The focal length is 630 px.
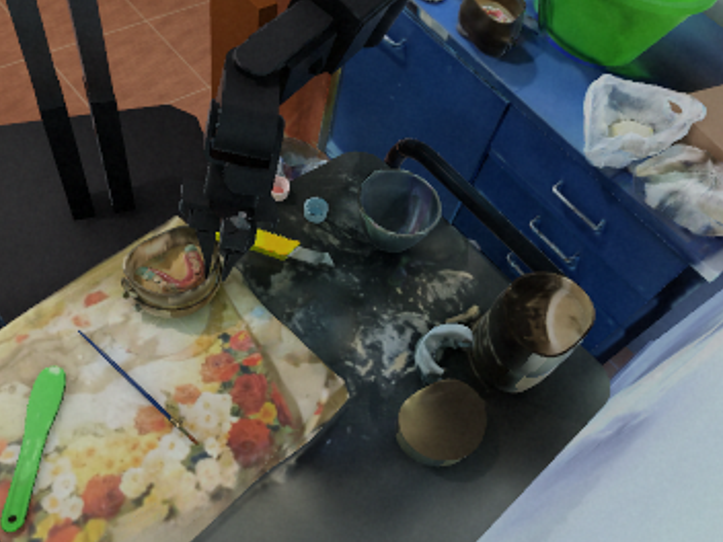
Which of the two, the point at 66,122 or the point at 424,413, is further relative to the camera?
the point at 66,122

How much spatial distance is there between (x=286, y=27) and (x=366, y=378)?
40.0 cm

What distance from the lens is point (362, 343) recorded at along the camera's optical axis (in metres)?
0.764

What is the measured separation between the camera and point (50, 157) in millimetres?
1632

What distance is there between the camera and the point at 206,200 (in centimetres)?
67.2

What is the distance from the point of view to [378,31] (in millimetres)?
844

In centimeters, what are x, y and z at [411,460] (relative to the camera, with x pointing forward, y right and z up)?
(69.4, 5.7, -21.4)

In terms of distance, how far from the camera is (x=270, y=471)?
0.659 m

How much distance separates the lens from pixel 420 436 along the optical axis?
68.0 cm

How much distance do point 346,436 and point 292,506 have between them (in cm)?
9.6

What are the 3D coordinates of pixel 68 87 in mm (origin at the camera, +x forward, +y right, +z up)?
(2110, -949, 593)

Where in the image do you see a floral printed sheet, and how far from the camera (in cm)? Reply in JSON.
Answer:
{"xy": [140, 514], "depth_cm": 61.1}

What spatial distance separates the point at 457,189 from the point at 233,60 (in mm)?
357

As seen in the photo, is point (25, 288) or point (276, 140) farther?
point (25, 288)

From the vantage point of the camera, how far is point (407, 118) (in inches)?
52.97

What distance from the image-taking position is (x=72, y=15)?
1131 mm

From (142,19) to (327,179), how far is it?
1.810m

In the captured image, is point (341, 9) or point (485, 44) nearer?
point (341, 9)
